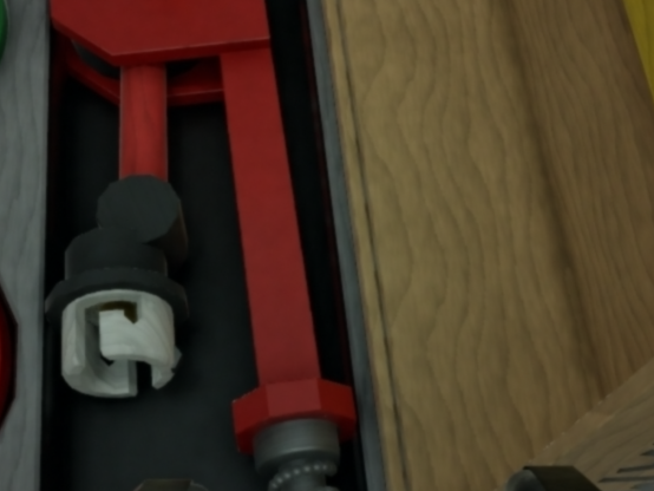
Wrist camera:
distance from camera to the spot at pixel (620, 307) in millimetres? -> ~225 mm.
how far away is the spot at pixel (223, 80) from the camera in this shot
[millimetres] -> ~277 mm.
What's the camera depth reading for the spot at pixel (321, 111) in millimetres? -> ~277 mm.
